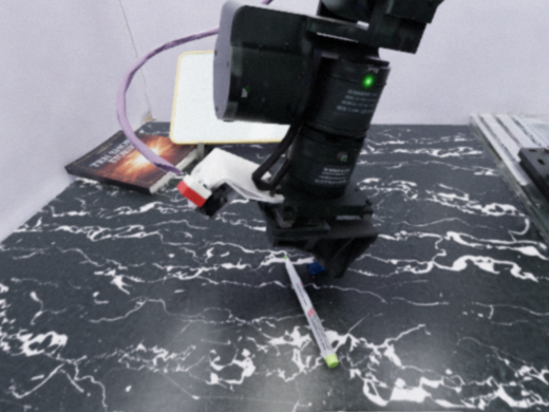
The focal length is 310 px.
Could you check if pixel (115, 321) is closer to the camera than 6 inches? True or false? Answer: false
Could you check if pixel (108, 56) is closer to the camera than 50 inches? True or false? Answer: true
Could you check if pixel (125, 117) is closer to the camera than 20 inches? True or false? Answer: true
